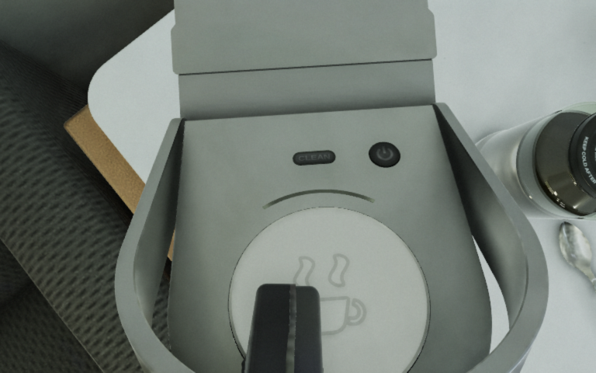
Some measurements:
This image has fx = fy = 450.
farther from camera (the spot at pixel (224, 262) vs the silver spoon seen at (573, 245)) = silver spoon seen at (573, 245)
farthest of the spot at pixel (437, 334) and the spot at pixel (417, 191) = spot at pixel (417, 191)
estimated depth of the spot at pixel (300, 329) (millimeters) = 70
